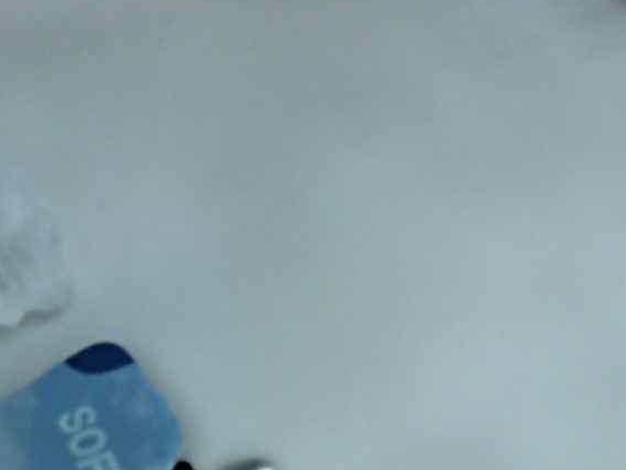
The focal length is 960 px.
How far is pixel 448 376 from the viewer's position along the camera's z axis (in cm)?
78.9

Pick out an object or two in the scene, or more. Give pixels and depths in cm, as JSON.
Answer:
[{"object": "blue packet", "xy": [99, 443], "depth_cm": 66.7}]

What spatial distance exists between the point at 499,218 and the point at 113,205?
327 mm

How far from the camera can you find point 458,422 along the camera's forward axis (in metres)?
0.774

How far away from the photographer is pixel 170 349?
2.483ft

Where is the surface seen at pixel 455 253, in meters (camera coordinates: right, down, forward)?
(0.117, 0.017, 0.835)

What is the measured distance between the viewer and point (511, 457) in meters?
0.770

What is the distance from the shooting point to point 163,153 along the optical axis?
82.8cm

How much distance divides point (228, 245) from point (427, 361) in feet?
0.613

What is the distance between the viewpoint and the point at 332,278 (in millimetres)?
806

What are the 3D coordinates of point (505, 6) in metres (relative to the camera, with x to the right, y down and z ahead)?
(0.172, -0.207, 0.948)

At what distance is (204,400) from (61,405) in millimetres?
120

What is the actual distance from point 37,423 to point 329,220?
304mm

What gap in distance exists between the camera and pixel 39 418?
0.669 m

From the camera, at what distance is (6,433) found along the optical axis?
0.660 metres
